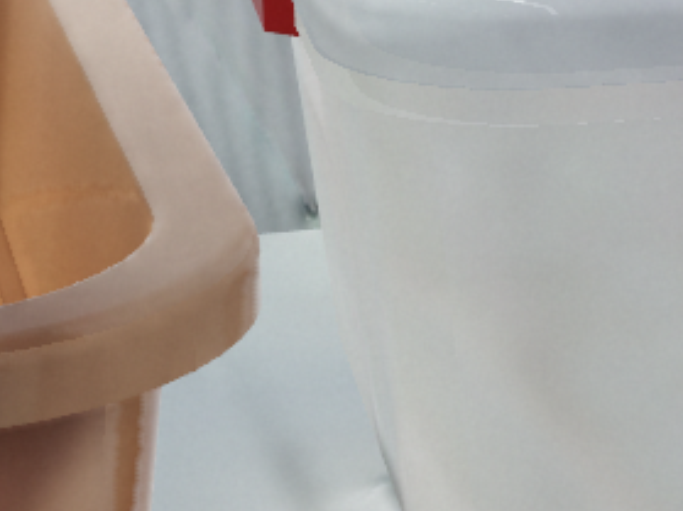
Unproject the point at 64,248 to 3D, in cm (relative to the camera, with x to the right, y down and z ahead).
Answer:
(-3.7, -0.1, 44.3)

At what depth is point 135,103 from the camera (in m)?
0.41

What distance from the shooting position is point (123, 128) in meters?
0.40

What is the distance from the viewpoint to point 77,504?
13.97 inches

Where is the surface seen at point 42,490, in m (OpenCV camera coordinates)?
(-0.032, 0.025, 0.350)

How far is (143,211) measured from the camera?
37.7 cm

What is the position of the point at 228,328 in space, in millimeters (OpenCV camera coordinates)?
(-12, 8, 351)

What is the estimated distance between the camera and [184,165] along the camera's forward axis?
385 millimetres

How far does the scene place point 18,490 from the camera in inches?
13.71

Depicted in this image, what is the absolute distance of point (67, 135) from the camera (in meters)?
0.44

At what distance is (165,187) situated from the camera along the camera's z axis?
377mm

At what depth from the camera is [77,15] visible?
453 millimetres
